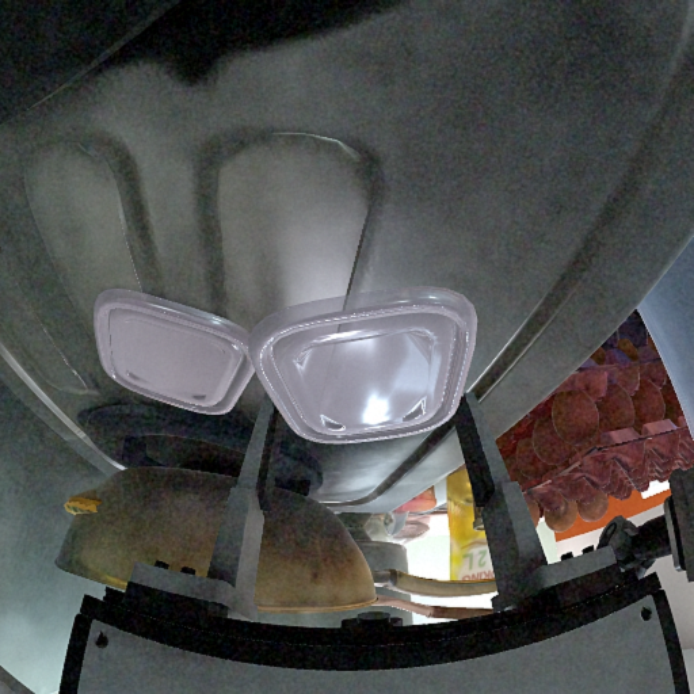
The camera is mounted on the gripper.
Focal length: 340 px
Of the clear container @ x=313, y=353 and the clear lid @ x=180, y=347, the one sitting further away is the clear lid.
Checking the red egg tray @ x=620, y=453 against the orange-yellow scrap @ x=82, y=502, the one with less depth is the orange-yellow scrap.
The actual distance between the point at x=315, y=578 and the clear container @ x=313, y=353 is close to 0.150 meters.
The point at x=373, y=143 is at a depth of 0.075 meters.
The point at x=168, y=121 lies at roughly 0.066 meters from the camera.
